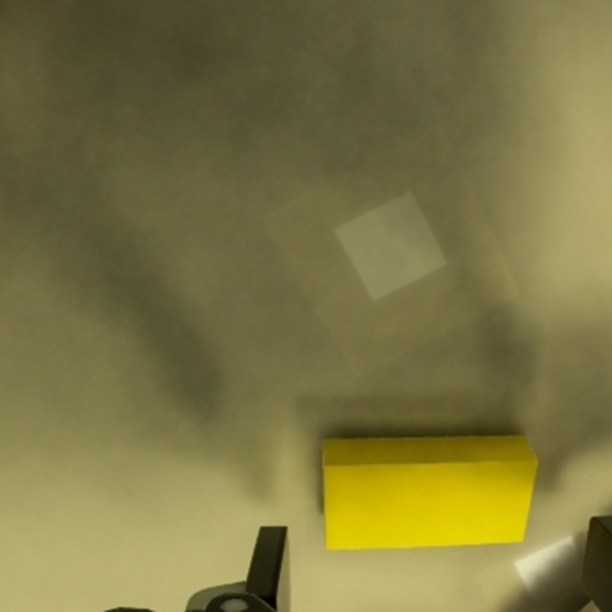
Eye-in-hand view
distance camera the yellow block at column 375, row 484 6.5 in.
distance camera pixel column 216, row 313 6.6 in.
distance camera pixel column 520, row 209 6.2 in.
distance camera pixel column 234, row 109 6.0 in.
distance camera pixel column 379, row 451 6.7 in.
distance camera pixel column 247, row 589 4.6 in.
